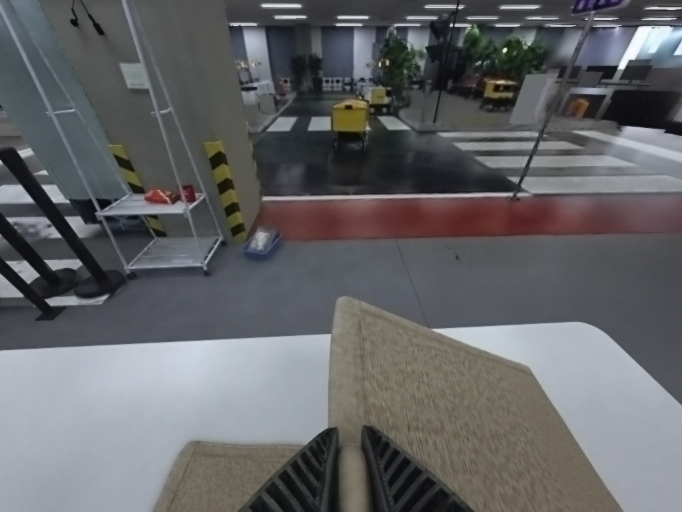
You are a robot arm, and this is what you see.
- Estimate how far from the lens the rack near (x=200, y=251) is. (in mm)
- Roughly 1733 mm.
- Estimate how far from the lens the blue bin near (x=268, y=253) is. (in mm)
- Roughly 1962 mm.
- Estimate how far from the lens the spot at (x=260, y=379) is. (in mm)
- Roughly 422 mm.
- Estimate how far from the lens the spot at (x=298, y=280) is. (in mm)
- Roughly 1786 mm.
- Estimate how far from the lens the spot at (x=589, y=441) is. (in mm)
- Roughly 351 mm.
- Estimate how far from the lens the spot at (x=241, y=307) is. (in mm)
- Roughly 1590 mm.
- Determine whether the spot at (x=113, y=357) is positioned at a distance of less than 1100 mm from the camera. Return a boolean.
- true
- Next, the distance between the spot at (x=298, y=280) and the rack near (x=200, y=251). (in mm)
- About 686 mm, straight-line.
